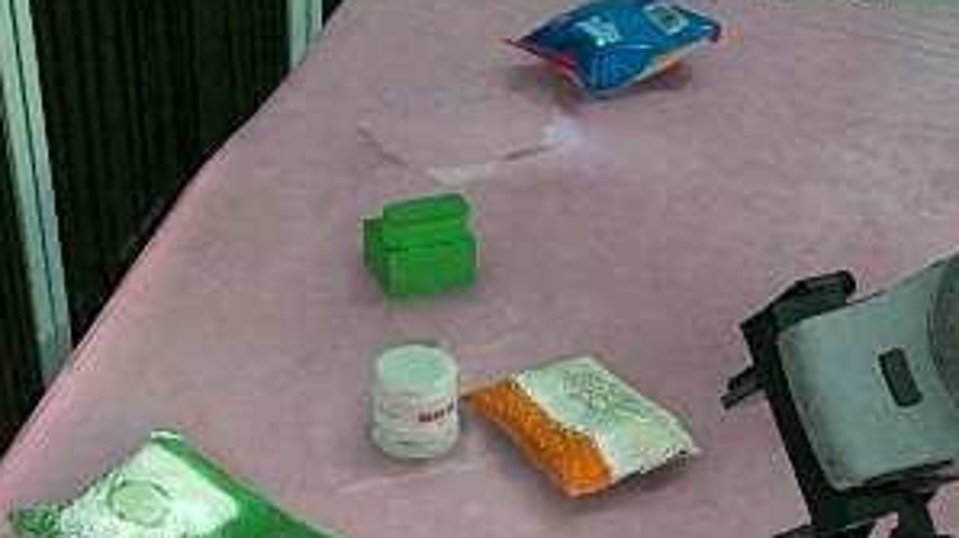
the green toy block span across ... 83mm
